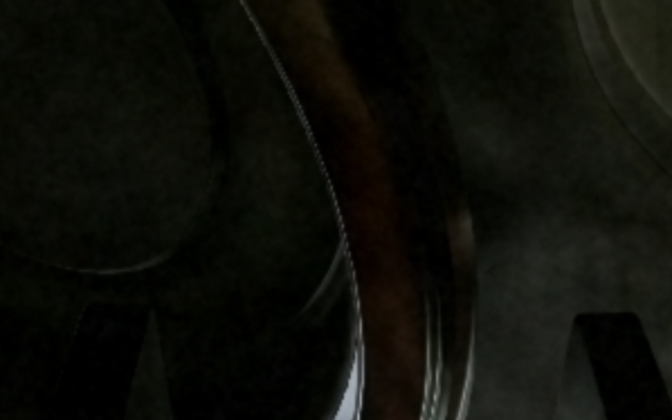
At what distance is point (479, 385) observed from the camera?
159mm

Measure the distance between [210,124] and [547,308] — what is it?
6.2cm

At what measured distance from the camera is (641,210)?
0.419 ft

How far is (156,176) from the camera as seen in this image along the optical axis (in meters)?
0.155

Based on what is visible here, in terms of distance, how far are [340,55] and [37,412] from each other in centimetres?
14.0

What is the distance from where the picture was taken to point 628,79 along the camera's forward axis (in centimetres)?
13.0

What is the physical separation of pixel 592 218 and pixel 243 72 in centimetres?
5.8

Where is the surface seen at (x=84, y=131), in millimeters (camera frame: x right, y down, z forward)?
(-44, -14, 156)

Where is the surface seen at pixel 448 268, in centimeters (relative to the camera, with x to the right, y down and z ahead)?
(1.2, 0.6, 9.2)

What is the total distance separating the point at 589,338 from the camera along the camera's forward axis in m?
0.094

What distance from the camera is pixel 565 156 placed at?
0.127m

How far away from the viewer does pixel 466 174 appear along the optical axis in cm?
13.5

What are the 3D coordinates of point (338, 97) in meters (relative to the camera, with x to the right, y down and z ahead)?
(0.000, -0.010, 0.081)

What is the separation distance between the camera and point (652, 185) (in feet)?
0.409

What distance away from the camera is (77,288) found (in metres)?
0.185

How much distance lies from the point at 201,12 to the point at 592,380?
0.080 m
